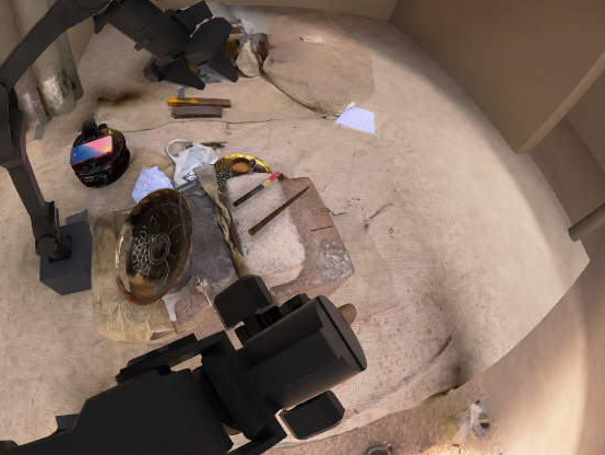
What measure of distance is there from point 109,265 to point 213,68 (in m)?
0.378

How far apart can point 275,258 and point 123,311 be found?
0.272 m

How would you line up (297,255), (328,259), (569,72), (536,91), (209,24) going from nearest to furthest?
(209,24) < (297,255) < (328,259) < (569,72) < (536,91)

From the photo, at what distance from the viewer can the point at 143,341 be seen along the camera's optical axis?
0.413 m

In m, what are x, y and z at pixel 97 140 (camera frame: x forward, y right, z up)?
(0.736, -0.646, 0.279)

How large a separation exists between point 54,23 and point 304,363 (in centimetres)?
43.8

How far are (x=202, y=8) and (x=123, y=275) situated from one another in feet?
1.495

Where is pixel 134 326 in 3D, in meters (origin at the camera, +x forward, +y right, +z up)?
(0.405, -0.275, -0.161)

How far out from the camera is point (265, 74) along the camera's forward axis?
123.2 centimetres

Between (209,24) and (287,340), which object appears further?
(209,24)

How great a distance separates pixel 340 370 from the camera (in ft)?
0.493

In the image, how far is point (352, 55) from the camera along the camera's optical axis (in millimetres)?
1578

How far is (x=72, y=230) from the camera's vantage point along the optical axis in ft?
1.892

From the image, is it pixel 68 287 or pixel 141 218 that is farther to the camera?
pixel 68 287

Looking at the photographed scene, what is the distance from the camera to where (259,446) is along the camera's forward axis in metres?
0.128

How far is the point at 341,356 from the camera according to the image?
14.8 cm

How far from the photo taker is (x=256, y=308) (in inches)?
11.14
